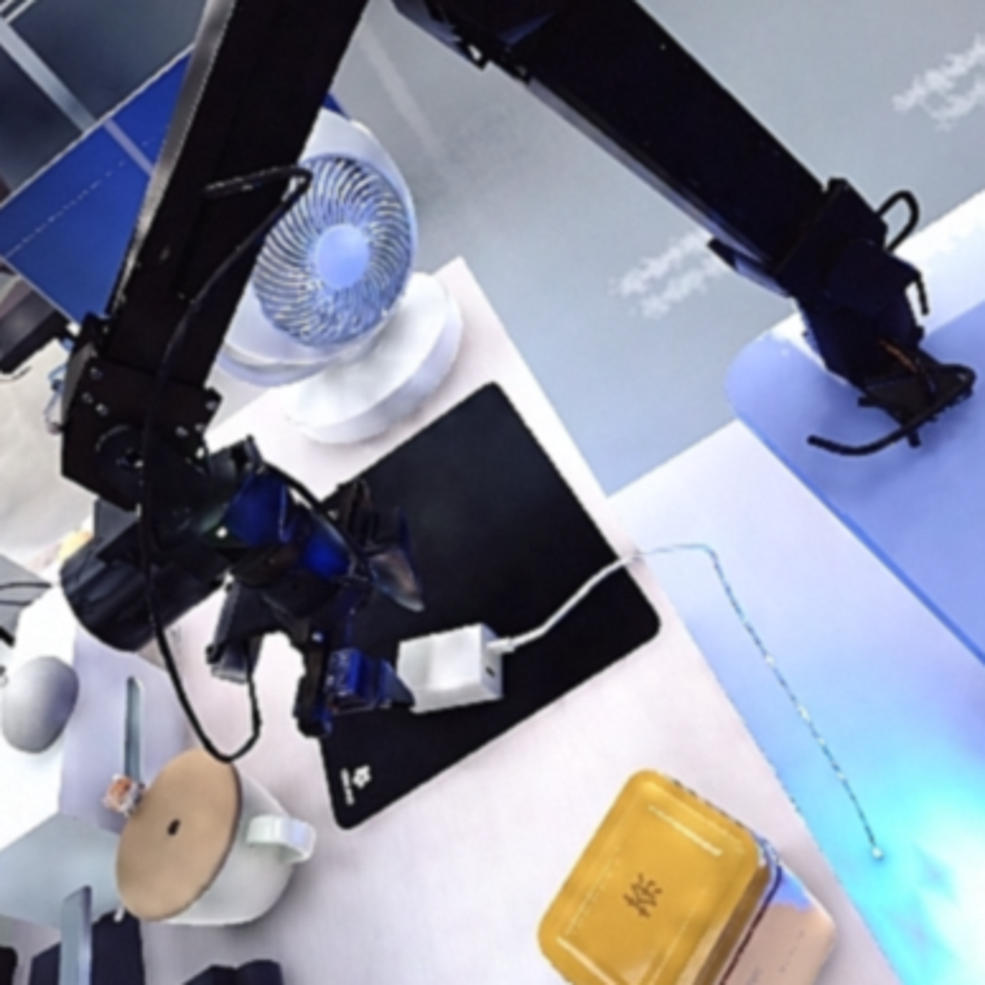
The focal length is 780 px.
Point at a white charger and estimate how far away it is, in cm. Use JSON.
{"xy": [456, 660], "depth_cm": 51.6}
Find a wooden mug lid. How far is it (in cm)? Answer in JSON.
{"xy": [199, 795], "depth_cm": 50.5}
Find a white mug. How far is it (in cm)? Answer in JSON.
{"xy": [258, 856], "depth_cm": 49.3}
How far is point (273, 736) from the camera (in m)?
0.609
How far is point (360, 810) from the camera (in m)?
0.524
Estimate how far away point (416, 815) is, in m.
0.503
